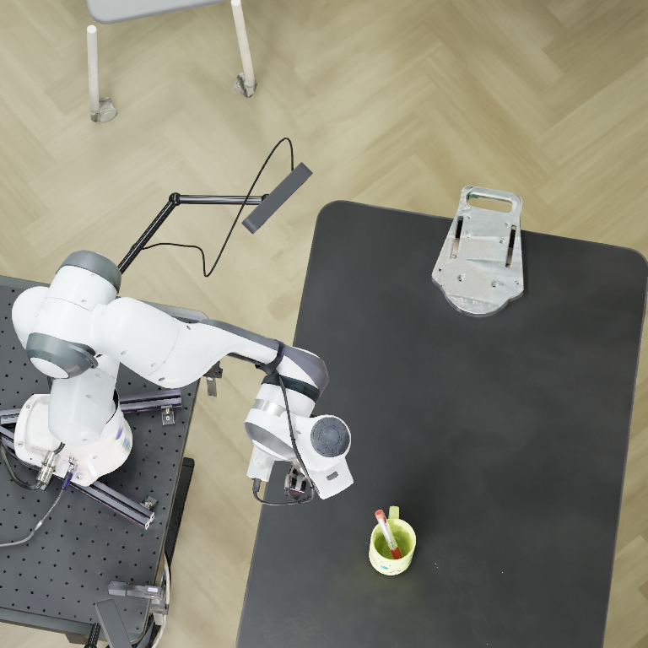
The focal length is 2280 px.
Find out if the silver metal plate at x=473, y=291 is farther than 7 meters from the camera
no
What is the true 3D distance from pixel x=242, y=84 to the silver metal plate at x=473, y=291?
1.21 meters
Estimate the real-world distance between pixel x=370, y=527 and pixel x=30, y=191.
1.52 meters
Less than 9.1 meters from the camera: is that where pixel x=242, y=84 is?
yes
